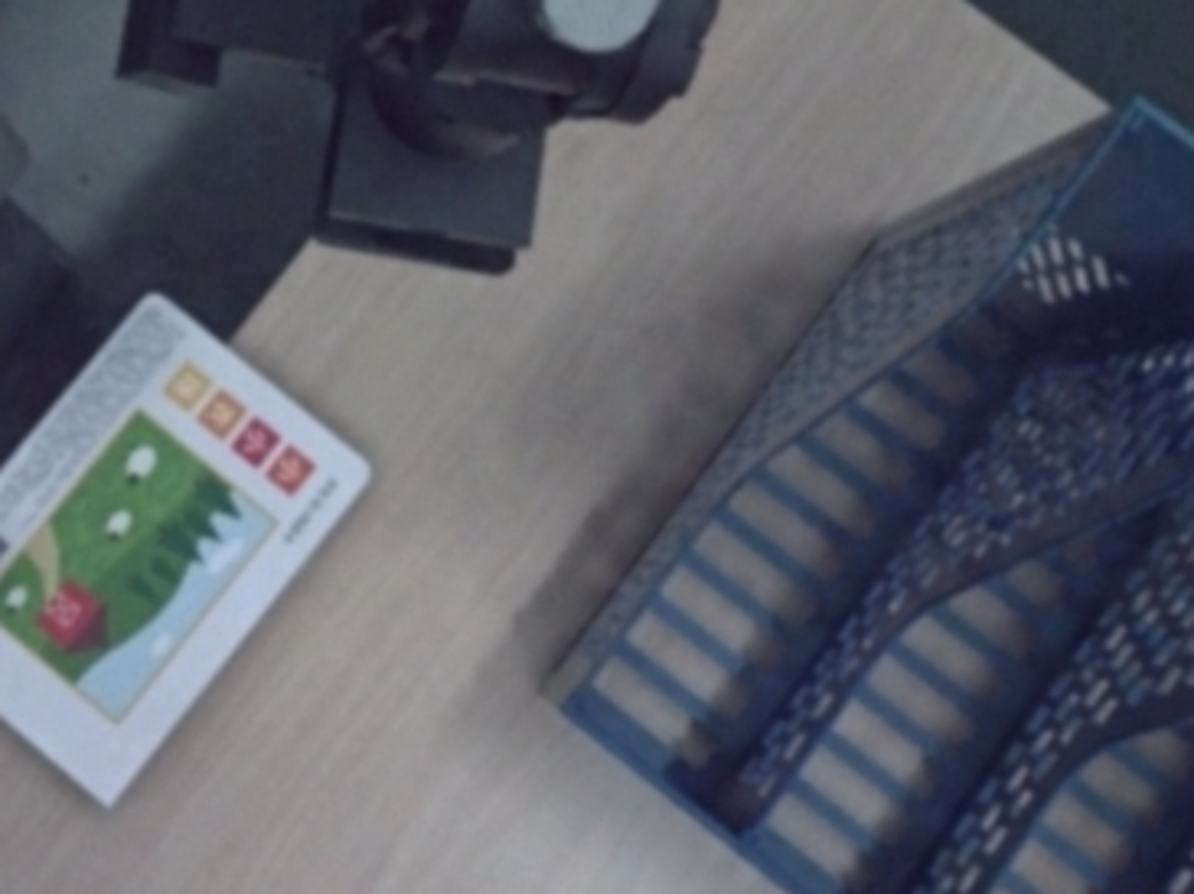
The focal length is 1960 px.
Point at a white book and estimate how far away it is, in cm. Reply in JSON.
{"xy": [89, 588], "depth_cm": 82.7}
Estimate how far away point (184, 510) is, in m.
0.833
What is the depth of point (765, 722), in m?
0.828
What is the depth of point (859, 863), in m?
0.824
